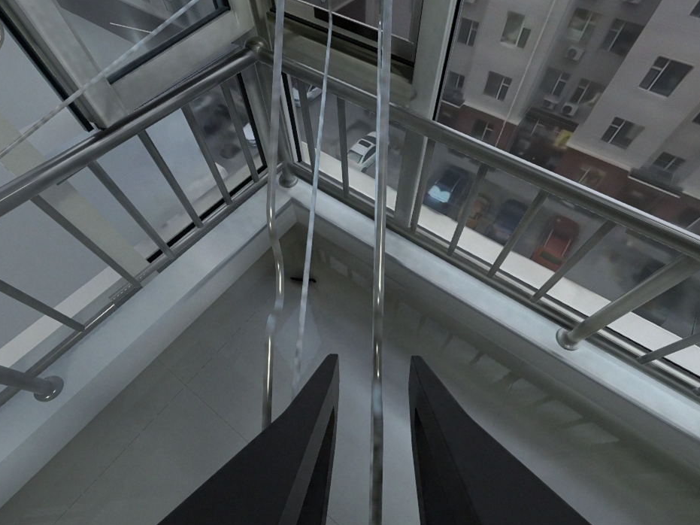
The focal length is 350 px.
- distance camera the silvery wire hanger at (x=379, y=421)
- 9.2 cm
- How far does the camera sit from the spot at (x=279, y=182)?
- 131.5 cm
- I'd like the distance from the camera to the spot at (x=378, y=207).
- 10.0 cm
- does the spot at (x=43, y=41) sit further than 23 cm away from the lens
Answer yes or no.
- Yes
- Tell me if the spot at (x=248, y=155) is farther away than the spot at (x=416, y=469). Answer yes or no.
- Yes
